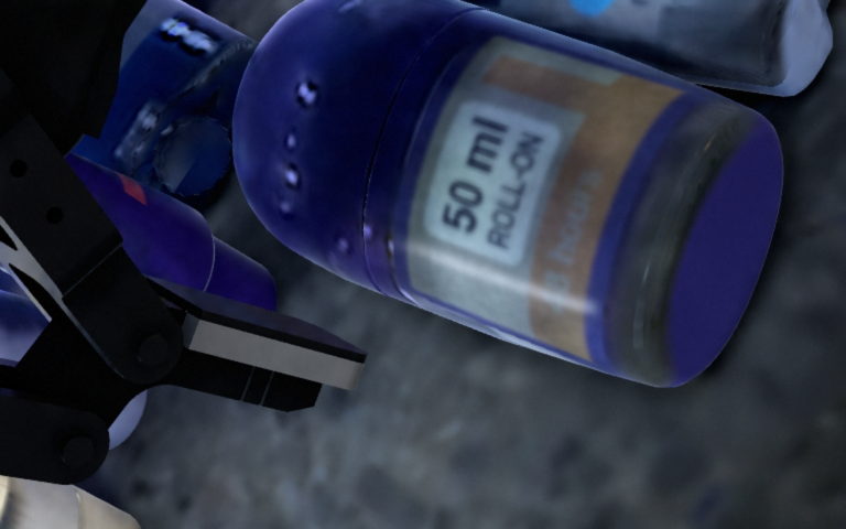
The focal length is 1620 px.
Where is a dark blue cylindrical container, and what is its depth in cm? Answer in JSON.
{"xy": [527, 180], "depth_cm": 27.5}
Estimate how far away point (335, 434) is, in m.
0.329
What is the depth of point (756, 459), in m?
0.275
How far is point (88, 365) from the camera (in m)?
0.250
